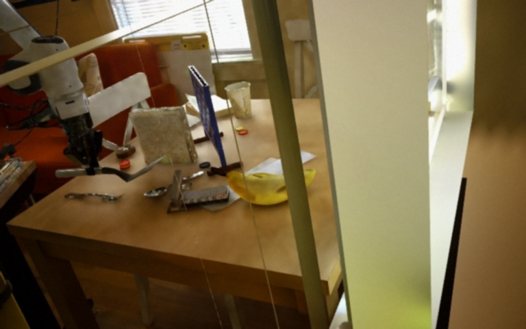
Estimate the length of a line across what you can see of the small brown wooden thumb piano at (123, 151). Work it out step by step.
Physical size ≈ 6.6 cm
Opposite edges: (116, 155), (134, 146)
Apparent size = sqrt((134 - 116)^2 + (155 - 146)^2) = 20 px
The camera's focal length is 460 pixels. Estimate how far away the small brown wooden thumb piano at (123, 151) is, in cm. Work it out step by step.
Distance from the camera = focal length * physical size / apparent size = 460 * 6.6 / 20 = 151.8 cm
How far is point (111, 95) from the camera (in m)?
1.643
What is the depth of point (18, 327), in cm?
63.6
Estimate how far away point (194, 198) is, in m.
1.101
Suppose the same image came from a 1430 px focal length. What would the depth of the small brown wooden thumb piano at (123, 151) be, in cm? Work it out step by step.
Distance from the camera = focal length * physical size / apparent size = 1430 * 6.6 / 20 = 471.9 cm
